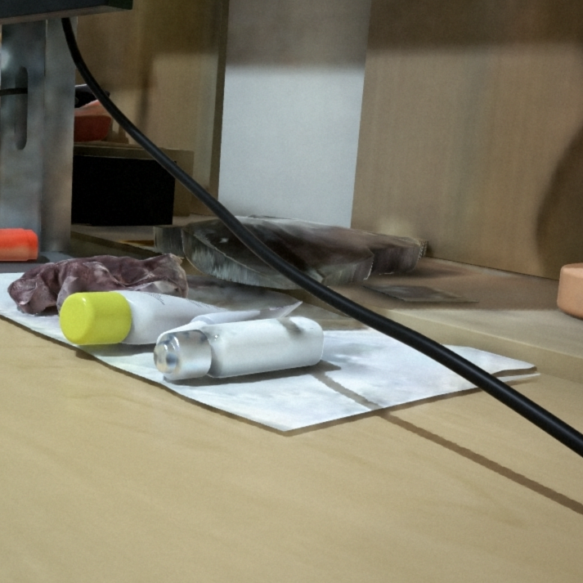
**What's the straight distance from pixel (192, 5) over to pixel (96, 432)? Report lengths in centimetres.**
77.3

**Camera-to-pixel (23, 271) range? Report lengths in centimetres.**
58.3

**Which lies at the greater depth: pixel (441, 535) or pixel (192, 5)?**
pixel (192, 5)

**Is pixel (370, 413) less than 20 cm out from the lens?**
no

